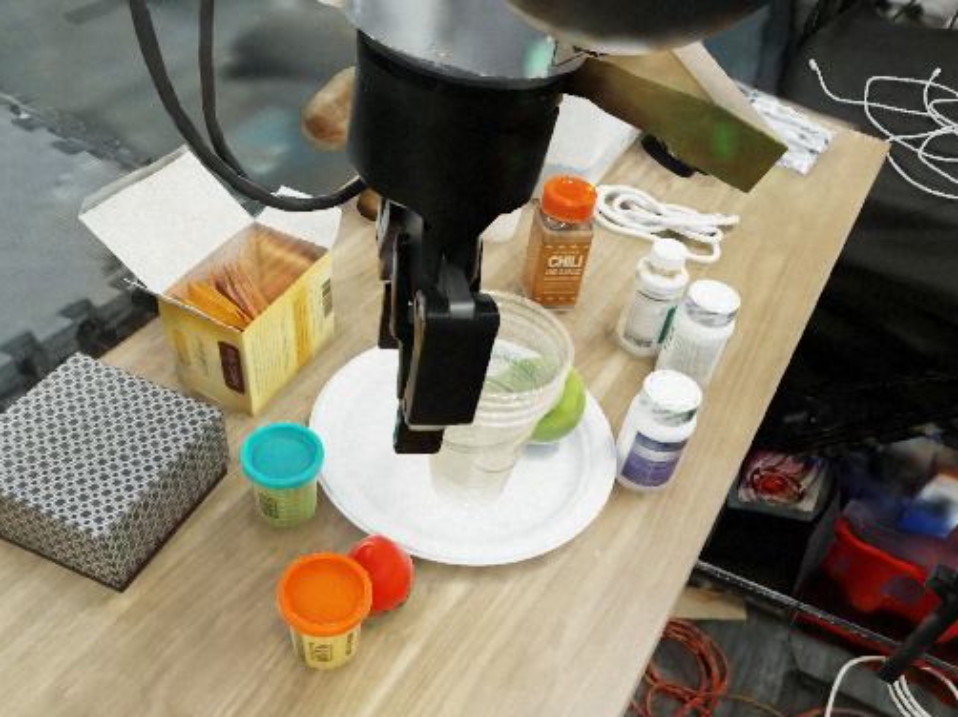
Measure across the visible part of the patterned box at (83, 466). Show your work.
True size ~ 12.4 cm
Opposite edges: (44, 554), (126, 371)
Apparent size = sqrt((126 - 44)**2 + (554 - 371)**2) = 201 px
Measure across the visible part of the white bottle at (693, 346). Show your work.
True size ~ 4.6 cm
Opposite edges: (666, 336), (721, 357)
Apparent size = sqrt((721 - 666)**2 + (357 - 336)**2) = 59 px
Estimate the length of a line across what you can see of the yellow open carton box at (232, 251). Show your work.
True size ~ 17.7 cm
Opposite edges: (173, 152), (302, 367)
Apparent size = sqrt((302 - 173)**2 + (367 - 152)**2) = 251 px
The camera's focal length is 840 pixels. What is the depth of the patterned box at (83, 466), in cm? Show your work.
Depth = focal length * true size / apparent size = 840 * 12.4 / 201 = 51.8 cm
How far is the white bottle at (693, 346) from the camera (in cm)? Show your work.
Depth = focal length * true size / apparent size = 840 * 4.6 / 59 = 65.5 cm
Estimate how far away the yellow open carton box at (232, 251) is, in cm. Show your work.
Depth = focal length * true size / apparent size = 840 * 17.7 / 251 = 59.2 cm
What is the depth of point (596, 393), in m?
0.674
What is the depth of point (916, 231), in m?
1.304
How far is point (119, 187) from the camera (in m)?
0.568
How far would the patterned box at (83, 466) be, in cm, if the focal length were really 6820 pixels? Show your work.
Depth = focal length * true size / apparent size = 6820 * 12.4 / 201 = 420.7 cm
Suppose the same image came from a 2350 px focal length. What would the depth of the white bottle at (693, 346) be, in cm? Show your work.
Depth = focal length * true size / apparent size = 2350 * 4.6 / 59 = 183.2 cm
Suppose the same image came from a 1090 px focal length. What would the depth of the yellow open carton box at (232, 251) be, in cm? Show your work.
Depth = focal length * true size / apparent size = 1090 * 17.7 / 251 = 76.9 cm
